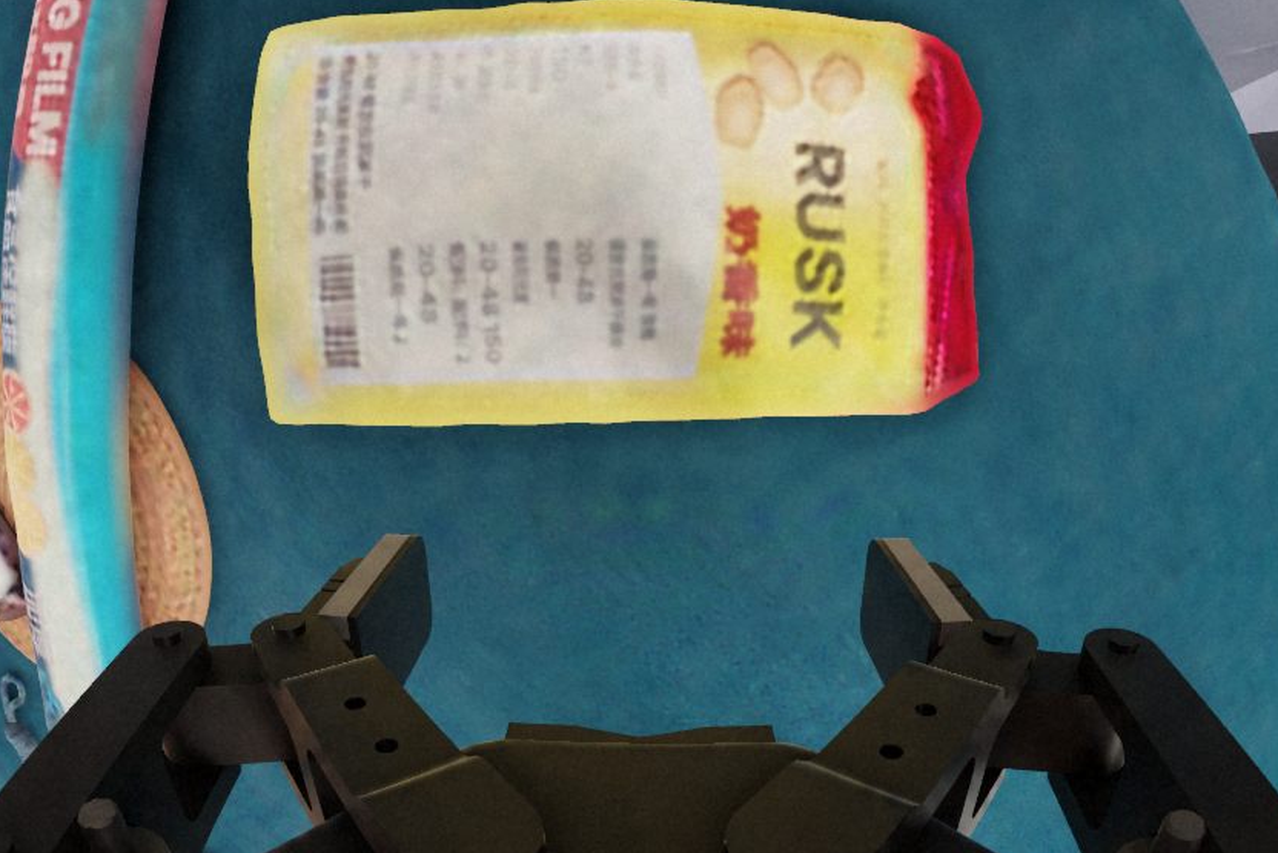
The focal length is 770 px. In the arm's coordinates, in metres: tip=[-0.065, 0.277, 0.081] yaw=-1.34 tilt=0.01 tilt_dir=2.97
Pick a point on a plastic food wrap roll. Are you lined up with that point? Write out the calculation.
Plastic food wrap roll: pixel (79, 36)
Going straight down, the gripper lands at: (649, 464)
Error right in the image ~ -0.159 m
Error up in the image ~ 0.130 m
Image right, in the arm's axes = (cos(yaw), sin(yaw)) = (cos(-1.34), sin(-1.34)) = (0.229, -0.973)
Image up, in the arm's axes = (-sin(yaw), cos(yaw)) = (0.973, 0.229)
Move = error right * image right + error up * image up = -0.159 * (0.229, -0.973) + 0.130 * (0.973, 0.229) = (0.090, 0.184) m
Target = tip + move = (-0.065, 0.277) + (0.090, 0.184) = (0.025, 0.461) m
Distance to move = sqrt(0.090**2 + 0.184**2) = 0.205 m
Lined up (within 0.02 m)? 0.205 >= 0.02, so no
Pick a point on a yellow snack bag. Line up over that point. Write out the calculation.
Yellow snack bag: pixel (572, 202)
Going straight down, the gripper lands at: (649, 464)
Error right in the image ~ -0.017 m
Error up in the image ~ 0.072 m
Image right, in the arm's axes = (cos(yaw), sin(yaw)) = (cos(-1.34), sin(-1.34)) = (0.229, -0.973)
Image up, in the arm's axes = (-sin(yaw), cos(yaw)) = (0.973, 0.229)
Move = error right * image right + error up * image up = -0.017 * (0.229, -0.973) + 0.072 * (0.973, 0.229) = (0.066, 0.033) m
Target = tip + move = (-0.065, 0.277) + (0.066, 0.033) = (0.001, 0.310) m
Distance to move = sqrt(0.066**2 + 0.033**2) = 0.074 m
Already lined up (within 0.02 m)? 0.074 >= 0.02, so no
